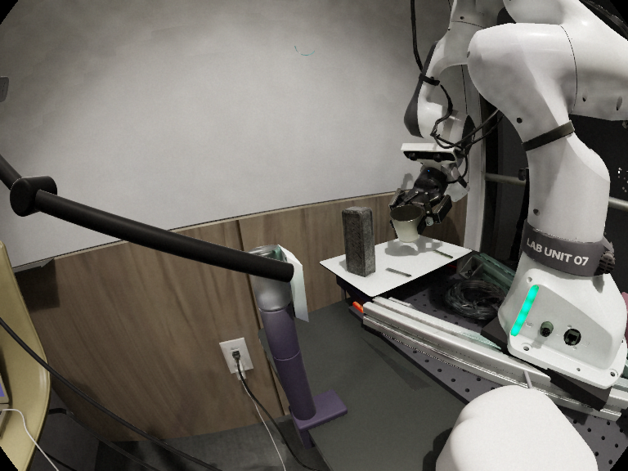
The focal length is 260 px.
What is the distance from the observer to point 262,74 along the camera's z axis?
0.581 m

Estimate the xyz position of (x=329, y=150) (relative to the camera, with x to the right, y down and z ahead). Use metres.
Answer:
(0.043, -0.239, 0.708)

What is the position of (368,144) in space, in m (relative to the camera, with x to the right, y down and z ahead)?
(0.165, -0.277, 0.747)

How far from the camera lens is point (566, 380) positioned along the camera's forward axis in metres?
0.156

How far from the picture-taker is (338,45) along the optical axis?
0.625 metres

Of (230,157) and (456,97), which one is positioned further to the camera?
(456,97)

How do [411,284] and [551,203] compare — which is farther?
[411,284]

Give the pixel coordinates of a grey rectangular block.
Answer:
[353, 228]

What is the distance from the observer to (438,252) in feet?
1.749

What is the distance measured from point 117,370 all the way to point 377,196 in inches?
42.10

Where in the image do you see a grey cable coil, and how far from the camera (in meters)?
[466, 311], 0.381 meters

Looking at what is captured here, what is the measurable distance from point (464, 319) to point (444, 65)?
0.538m

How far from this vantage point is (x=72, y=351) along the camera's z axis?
0.547 metres

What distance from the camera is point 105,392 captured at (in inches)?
24.41

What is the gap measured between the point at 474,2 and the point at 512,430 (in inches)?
26.62

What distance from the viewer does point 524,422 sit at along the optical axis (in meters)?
0.114

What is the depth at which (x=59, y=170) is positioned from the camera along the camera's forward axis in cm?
43.7

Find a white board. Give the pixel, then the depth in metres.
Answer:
[392, 257], 0.551 metres

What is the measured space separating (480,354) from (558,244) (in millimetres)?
160

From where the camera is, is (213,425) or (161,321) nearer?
(161,321)

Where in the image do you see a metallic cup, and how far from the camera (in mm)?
(406, 213), 549 mm
